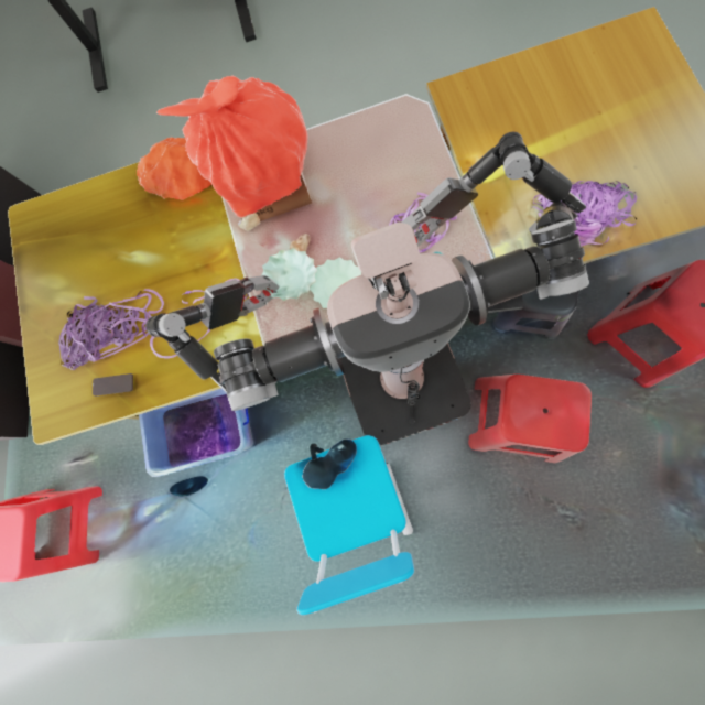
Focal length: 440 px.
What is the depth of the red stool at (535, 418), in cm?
173.6
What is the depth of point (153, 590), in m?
2.122
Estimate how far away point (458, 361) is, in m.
2.177
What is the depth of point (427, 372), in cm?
193.6
